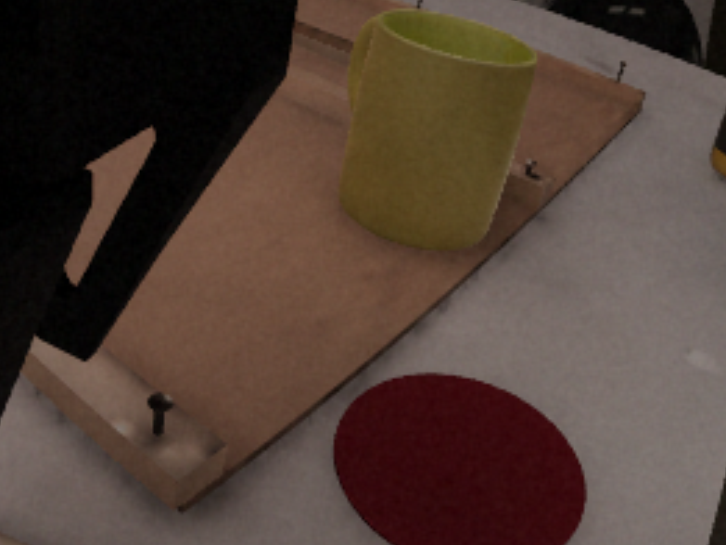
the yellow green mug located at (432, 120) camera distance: 31.6 centimetres.
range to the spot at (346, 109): 45.5 centimetres.
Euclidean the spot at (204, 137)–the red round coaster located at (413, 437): 16.3 centimetres.
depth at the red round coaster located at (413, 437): 25.5 centimetres.
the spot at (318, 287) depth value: 31.1 centimetres.
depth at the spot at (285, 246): 33.1 centimetres.
